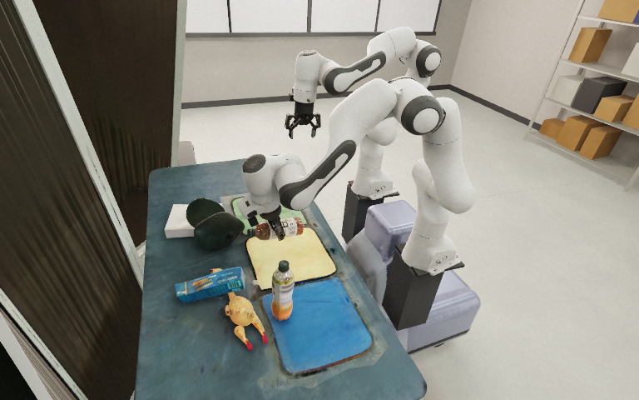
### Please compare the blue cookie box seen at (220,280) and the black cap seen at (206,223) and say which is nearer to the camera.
Looks like the blue cookie box.

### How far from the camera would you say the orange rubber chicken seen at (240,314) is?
Approximately 1019 mm.

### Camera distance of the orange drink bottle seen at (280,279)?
Estimated at 981 mm.

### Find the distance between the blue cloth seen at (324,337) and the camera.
Somewhere near 1034 mm.

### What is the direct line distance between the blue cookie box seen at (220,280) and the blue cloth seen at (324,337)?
It comes to 367 mm.

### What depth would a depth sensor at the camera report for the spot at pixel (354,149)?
925 mm, roughly.

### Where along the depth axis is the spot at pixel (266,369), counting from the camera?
About 948 mm from the camera.

